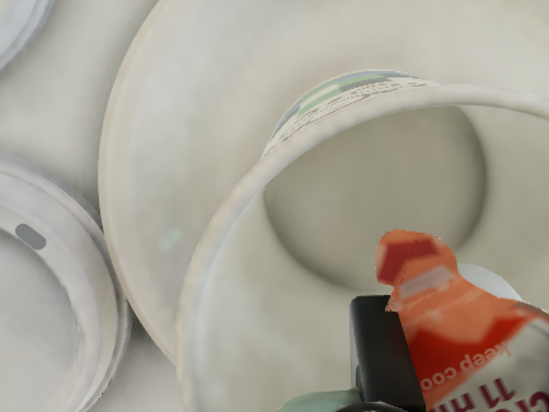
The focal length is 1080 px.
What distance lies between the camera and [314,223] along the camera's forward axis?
280 millimetres

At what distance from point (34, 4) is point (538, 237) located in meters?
0.132

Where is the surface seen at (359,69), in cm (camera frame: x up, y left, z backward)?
(3.5, -2.2, -27.7)

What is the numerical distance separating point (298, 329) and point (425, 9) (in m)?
0.088

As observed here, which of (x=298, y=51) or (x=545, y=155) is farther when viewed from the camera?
(x=298, y=51)

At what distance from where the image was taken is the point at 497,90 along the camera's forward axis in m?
0.164

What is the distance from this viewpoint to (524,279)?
247mm

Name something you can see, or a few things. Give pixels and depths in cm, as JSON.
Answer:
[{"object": "white cup lid", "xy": [6, 290], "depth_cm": 27.7}]

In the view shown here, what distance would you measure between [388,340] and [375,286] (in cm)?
13.7

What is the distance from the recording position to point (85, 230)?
0.920 ft

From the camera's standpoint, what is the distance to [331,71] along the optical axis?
0.907ft

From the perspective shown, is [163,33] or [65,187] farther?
[65,187]

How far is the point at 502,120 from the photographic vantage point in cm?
22.9

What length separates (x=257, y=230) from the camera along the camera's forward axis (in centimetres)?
26.0

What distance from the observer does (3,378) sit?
28.2 cm

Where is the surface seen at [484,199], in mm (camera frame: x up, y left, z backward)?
(2, -55, -279)

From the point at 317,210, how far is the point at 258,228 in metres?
0.022

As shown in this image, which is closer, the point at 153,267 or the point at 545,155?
the point at 545,155
